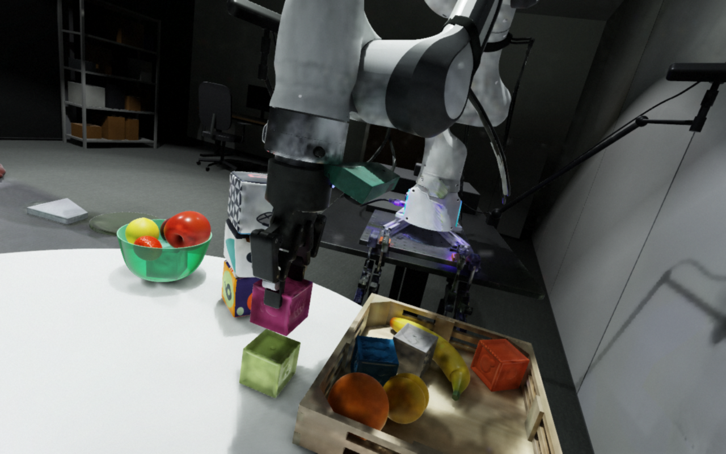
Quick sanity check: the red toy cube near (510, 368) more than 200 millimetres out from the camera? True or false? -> True.
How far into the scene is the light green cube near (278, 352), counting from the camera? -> About 466 millimetres.
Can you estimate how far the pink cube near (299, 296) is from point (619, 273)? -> About 1809 millimetres.
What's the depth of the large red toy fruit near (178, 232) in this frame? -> About 630 millimetres.
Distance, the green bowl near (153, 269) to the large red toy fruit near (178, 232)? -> About 73 millimetres.
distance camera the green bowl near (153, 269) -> About 616 millimetres.
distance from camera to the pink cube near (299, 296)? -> About 453 millimetres.
